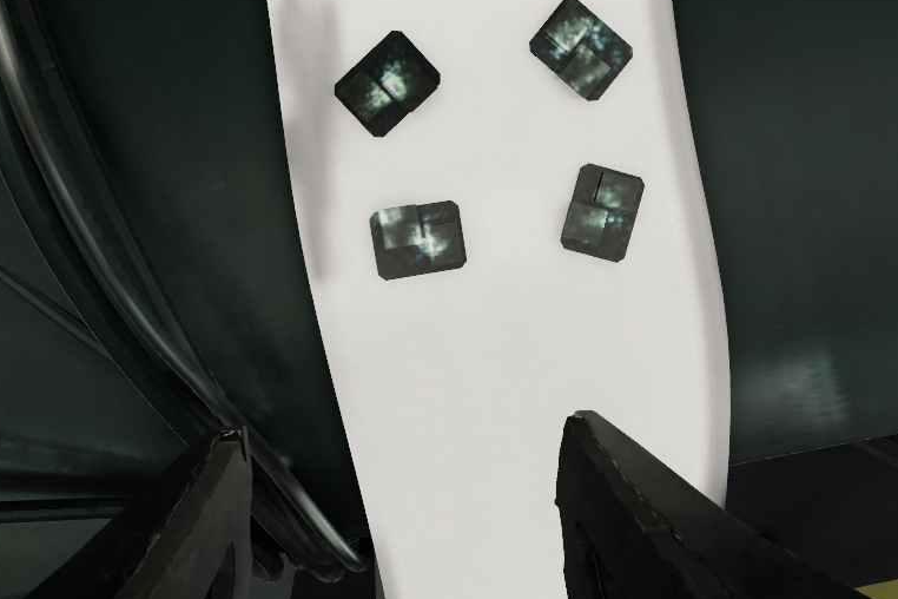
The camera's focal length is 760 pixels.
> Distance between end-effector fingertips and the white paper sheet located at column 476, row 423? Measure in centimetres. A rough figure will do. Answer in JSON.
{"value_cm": 8}
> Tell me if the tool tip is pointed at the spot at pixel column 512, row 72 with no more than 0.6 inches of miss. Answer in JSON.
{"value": false}
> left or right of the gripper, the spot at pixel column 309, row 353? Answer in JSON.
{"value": "left"}
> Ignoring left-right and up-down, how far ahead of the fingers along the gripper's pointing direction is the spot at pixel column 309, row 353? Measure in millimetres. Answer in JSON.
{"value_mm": 69}
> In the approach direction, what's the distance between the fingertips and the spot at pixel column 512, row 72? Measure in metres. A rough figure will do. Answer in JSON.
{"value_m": 0.09}
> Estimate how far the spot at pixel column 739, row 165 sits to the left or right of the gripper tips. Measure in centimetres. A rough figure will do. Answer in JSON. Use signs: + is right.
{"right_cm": 8}
